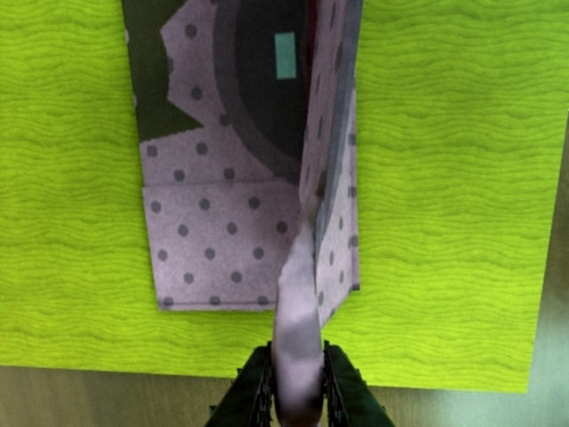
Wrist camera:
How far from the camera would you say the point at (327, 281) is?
19.1 cm
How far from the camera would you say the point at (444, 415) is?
34.6 cm
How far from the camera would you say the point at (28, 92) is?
23.7 cm
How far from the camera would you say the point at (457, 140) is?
21.6 cm
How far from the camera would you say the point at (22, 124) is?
24.2 cm
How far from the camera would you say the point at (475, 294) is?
23.5 cm
